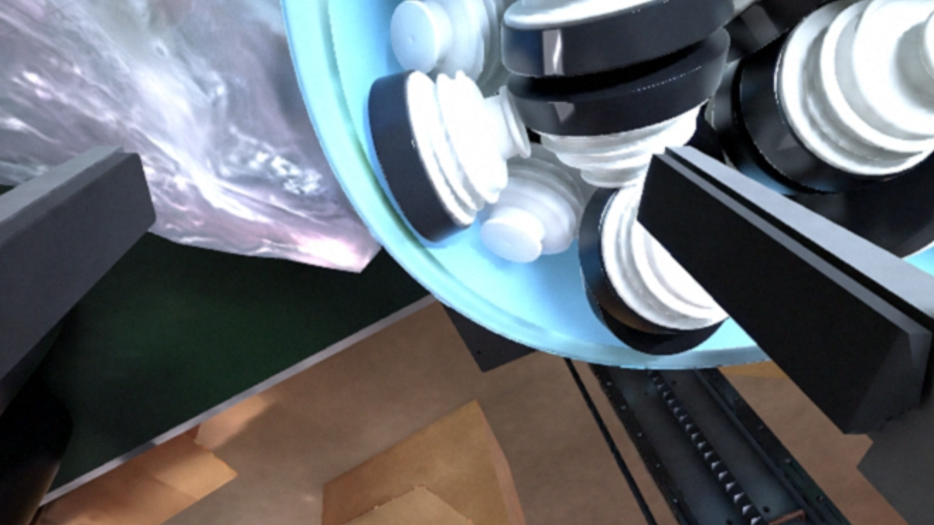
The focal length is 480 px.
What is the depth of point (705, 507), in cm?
53.3
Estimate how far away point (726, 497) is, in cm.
53.1
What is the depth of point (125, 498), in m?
1.020
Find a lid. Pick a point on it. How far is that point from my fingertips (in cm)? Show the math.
Where the fingertips would meet: at (398, 185), depth ≈ 8.0 cm
Lid: at (426, 169), depth ≈ 18.1 cm
Forward = object depth − fingertip depth = 18.1 − 8.0 = 10.1 cm
Right of the fingertips ≈ 0.8 cm
Down from the fingertips ≈ -1.6 cm
Straight-line distance = √(forward² + right² + down²) = √(10.1² + 0.8² + (-1.6)²) = 10.3 cm
